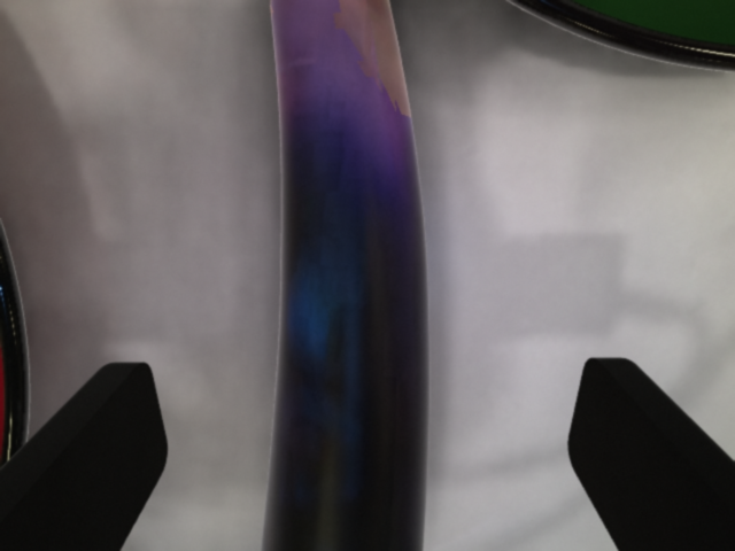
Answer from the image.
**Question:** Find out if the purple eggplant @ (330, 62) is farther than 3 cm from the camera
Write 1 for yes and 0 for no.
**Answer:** 1

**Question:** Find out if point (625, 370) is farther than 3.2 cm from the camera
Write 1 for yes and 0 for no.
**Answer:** 1

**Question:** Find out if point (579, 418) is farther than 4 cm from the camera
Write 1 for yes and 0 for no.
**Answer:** 1

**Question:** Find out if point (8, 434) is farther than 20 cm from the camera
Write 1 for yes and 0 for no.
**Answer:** 0

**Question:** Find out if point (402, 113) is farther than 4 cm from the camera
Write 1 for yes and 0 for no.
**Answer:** 1

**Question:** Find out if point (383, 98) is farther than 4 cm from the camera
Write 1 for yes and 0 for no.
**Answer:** 1

